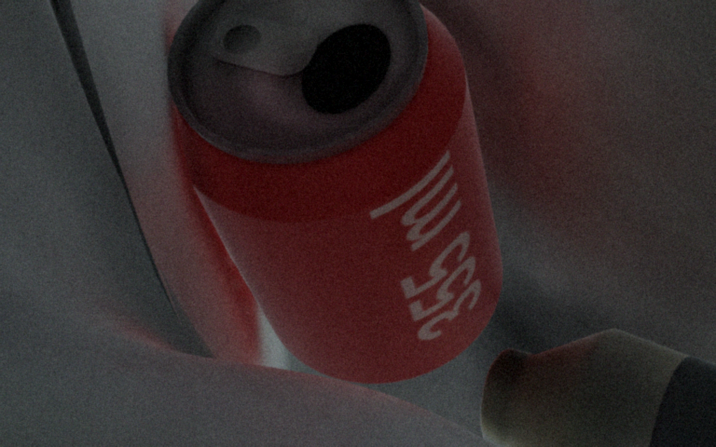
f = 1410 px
<question>What margin of depth does point 543,92 have over the red can @ 313,222? Measure in millimetres. Just the number.</question>
<answer>53</answer>
<question>What margin of depth does point 586,394 have over point 153,360? Measure in millimetres. Just the number.</question>
<answer>116</answer>
<question>What margin of depth does point 561,355 have over point 168,190? Measure in millimetres. Just the number.</question>
<answer>43</answer>
<question>What margin of depth does point 673,421 have over point 169,316? Measure in millimetres. Just the number.</question>
<answer>41</answer>
<question>Please determine how far apart point 543,92 and the red can @ 313,222 are. Measure in millimetres. Just the number.</question>
<answer>81</answer>
